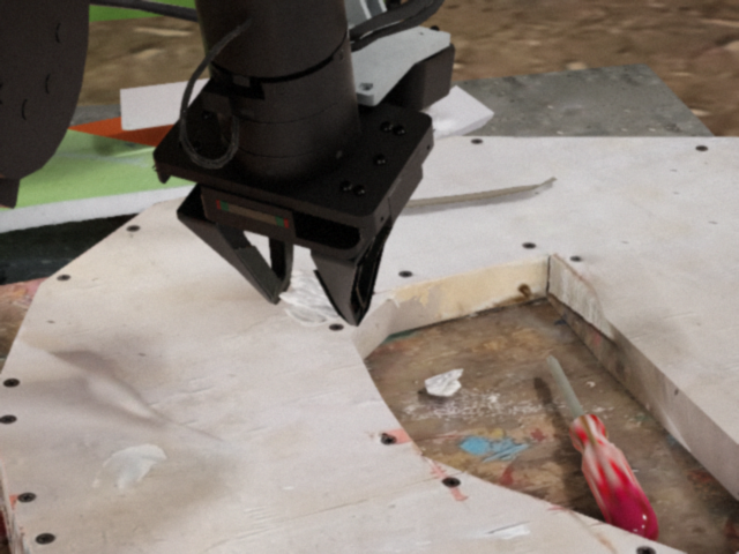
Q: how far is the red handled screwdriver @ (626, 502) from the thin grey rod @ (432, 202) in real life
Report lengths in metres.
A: 0.314 m
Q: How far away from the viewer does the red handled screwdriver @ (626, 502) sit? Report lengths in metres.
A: 0.815 m
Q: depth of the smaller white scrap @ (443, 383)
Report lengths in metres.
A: 0.941 m
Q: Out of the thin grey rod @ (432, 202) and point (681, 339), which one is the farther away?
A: the thin grey rod @ (432, 202)
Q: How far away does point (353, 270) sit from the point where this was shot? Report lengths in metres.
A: 0.720 m
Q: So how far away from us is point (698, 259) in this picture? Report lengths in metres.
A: 1.016 m
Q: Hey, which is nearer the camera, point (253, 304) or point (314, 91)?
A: point (314, 91)
